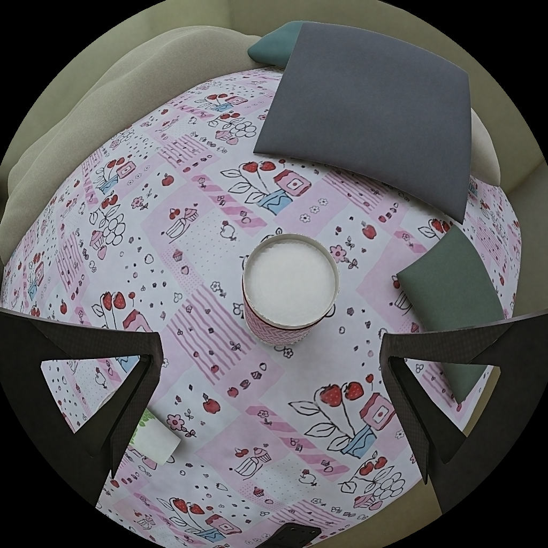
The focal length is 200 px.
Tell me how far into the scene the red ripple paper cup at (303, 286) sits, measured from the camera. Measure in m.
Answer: About 0.124 metres
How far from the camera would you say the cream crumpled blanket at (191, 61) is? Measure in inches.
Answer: About 15.0 inches
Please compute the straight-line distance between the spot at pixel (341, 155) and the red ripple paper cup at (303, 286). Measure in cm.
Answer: About 26.9 centimetres
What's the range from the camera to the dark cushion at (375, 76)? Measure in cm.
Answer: About 20.8 centimetres
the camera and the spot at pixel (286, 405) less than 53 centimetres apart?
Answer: Yes
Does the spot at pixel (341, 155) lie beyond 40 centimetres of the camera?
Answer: No
